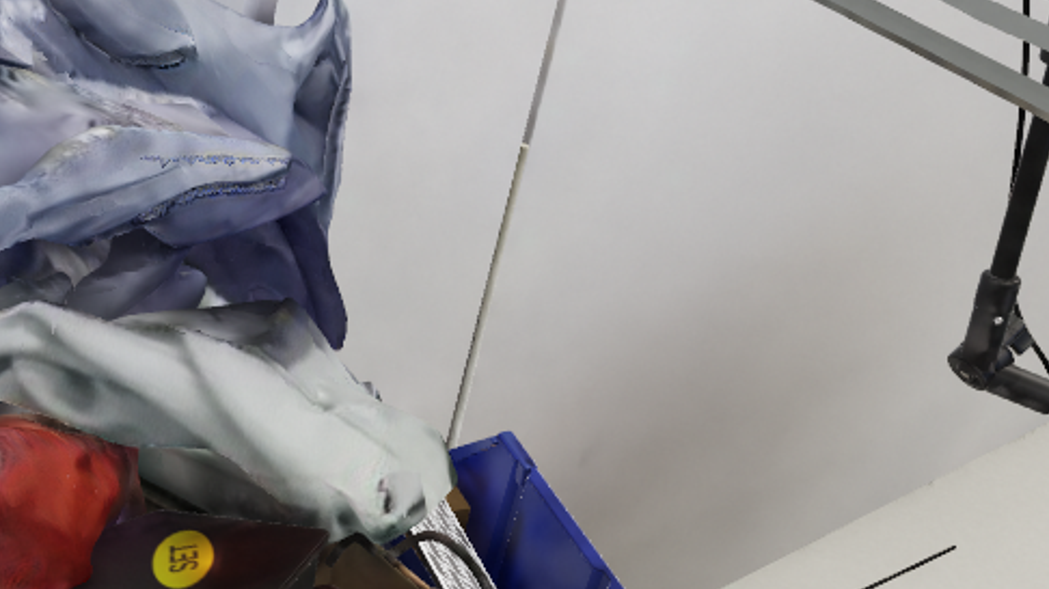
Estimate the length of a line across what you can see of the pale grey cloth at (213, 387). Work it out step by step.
True size ≈ 27.5 cm
Opposite edges: (30, 301), (444, 496)
Size in pixels = √((444 - 30)² + (496 - 301)²) = 458 px
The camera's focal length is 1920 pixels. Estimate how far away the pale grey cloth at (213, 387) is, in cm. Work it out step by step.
Distance from the camera = focal length · true size / size in pixels = 1920 · 27.5 / 458 = 115.3 cm
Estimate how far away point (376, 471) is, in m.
1.12
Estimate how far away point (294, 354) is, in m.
1.14
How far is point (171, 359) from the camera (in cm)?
111.8
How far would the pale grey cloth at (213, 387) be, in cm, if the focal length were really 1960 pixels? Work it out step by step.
Distance from the camera = focal length · true size / size in pixels = 1960 · 27.5 / 458 = 117.7 cm
